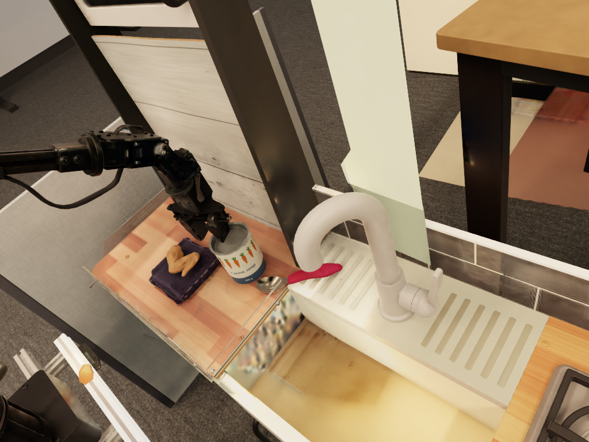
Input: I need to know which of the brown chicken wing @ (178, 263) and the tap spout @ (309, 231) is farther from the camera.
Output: brown chicken wing
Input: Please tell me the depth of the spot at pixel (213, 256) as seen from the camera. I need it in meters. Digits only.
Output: 0.695
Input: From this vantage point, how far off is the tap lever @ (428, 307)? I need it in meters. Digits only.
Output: 0.474
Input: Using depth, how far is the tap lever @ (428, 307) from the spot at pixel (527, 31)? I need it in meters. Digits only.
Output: 0.382
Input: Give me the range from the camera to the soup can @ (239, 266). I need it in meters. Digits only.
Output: 0.620
